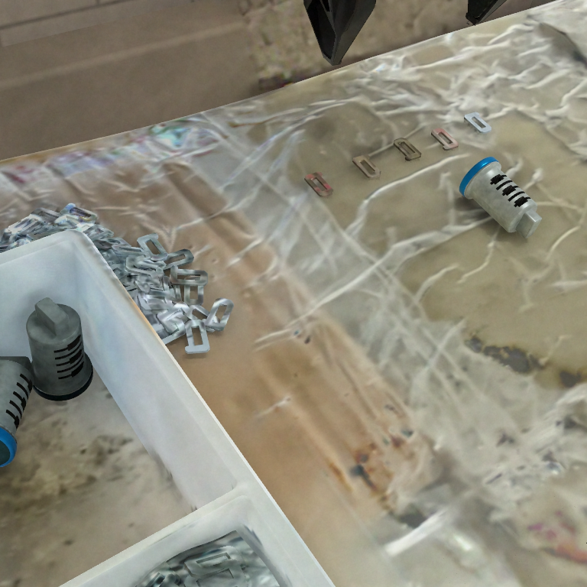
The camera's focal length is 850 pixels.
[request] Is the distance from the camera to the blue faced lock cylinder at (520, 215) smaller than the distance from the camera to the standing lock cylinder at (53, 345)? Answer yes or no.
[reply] No.
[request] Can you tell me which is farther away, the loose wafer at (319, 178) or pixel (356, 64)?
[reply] Pixel (356, 64).
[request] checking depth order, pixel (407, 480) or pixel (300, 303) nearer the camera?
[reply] Pixel (407, 480).
